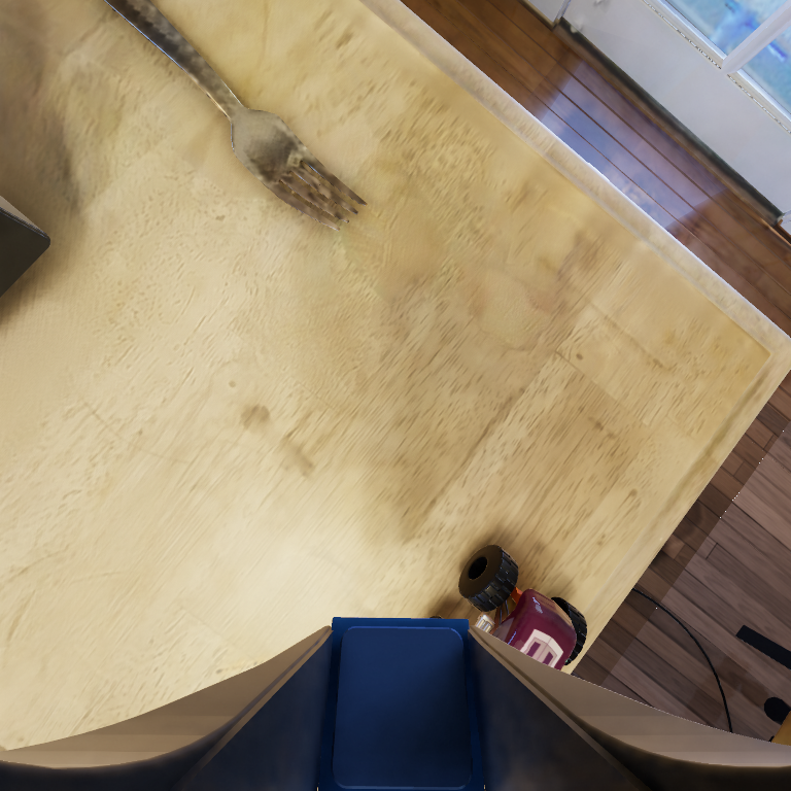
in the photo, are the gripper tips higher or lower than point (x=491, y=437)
lower
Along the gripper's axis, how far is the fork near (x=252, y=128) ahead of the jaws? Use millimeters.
151 mm
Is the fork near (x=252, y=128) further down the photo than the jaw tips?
no
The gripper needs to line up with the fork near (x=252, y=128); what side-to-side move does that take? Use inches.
2.5 in to the left
